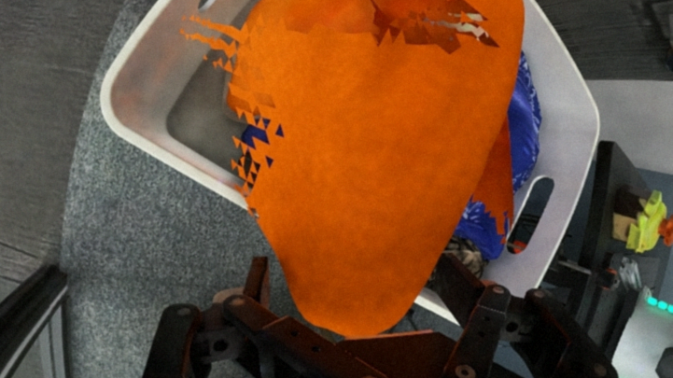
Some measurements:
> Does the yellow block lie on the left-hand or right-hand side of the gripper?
right
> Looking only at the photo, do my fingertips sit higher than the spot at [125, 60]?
no
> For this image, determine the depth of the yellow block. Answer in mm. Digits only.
281
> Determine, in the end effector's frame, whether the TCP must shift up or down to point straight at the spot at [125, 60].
up
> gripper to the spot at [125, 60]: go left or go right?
left
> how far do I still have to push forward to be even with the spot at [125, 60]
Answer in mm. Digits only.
13
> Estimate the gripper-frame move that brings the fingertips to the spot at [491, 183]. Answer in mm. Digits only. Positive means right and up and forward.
114, 31, 54
